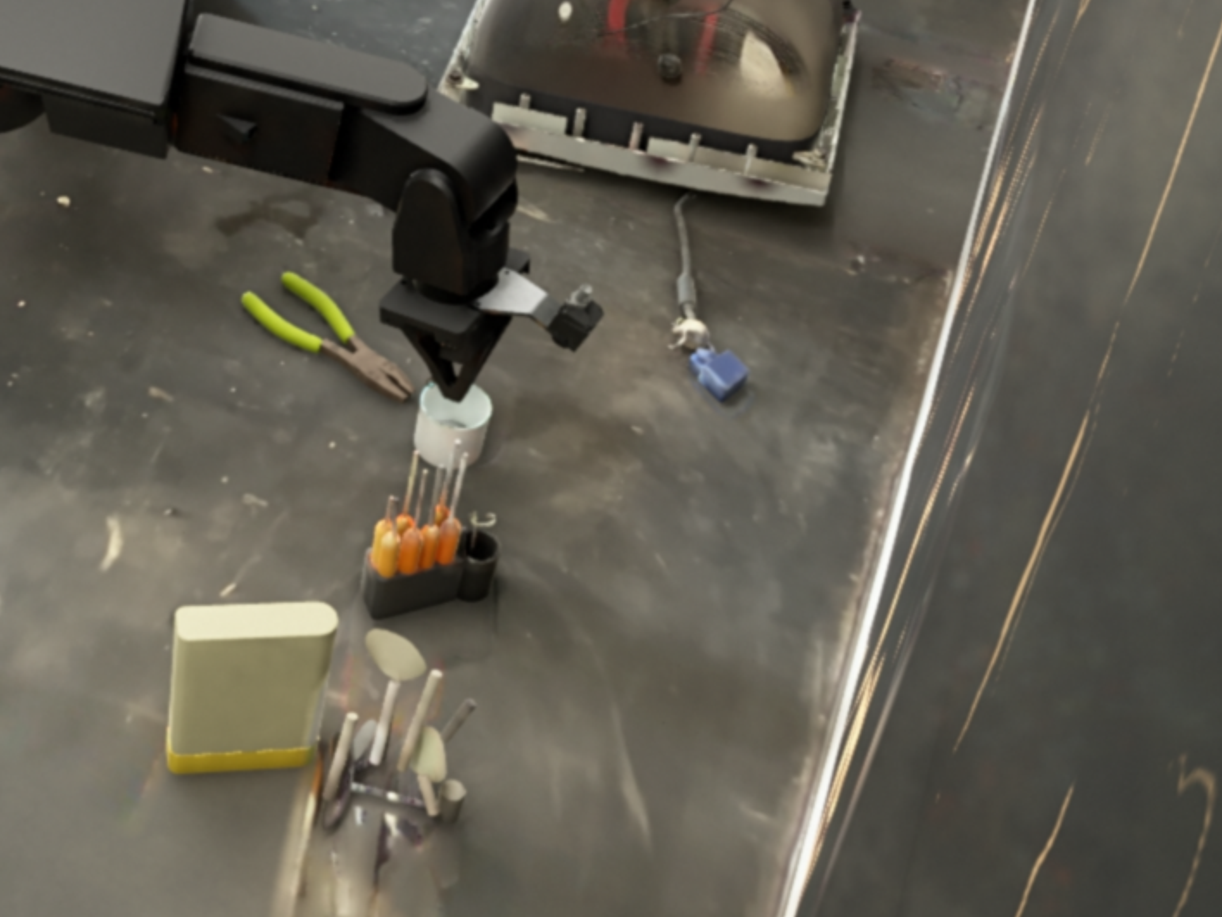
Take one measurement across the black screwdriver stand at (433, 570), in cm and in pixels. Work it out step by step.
Actual size ~ 9.4 cm
Edges: (361, 584), (498, 559)
Size in the image = sqrt((498 - 361)**2 + (584 - 559)**2) = 139 px
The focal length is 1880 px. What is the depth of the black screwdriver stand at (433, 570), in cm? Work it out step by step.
Distance = focal length * actual size / size in the image = 1880 * 9.4 / 139 = 127.1 cm
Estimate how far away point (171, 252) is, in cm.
146.4
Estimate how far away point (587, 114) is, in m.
1.556
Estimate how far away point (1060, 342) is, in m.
0.954
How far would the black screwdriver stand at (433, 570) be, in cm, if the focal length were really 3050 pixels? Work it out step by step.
Distance = focal length * actual size / size in the image = 3050 * 9.4 / 139 = 206.3 cm
